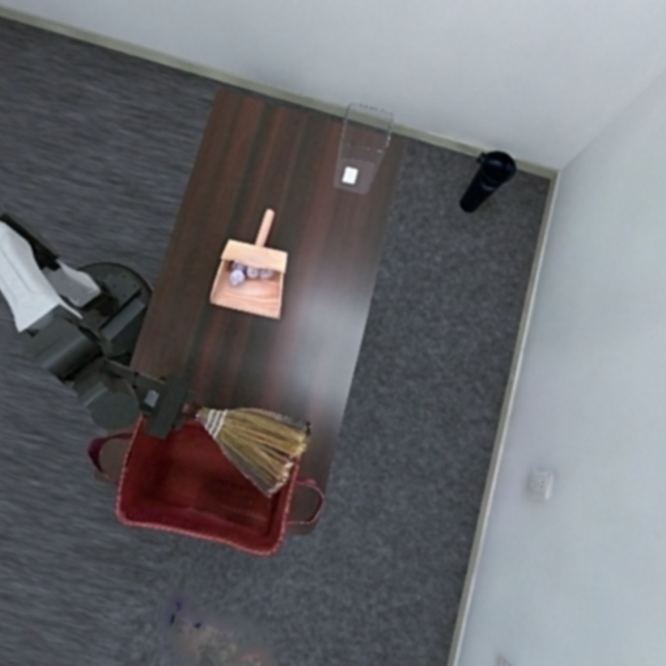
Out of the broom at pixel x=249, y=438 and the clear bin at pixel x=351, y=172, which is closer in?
That would be the broom.
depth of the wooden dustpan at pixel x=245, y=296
Somewhere near 39.1in.
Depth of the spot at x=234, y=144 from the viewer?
44.8in or so.
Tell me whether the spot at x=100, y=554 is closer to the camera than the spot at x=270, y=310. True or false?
false
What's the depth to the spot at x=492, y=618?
I'd say 49.5in.
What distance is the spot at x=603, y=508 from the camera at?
About 42.0in from the camera.
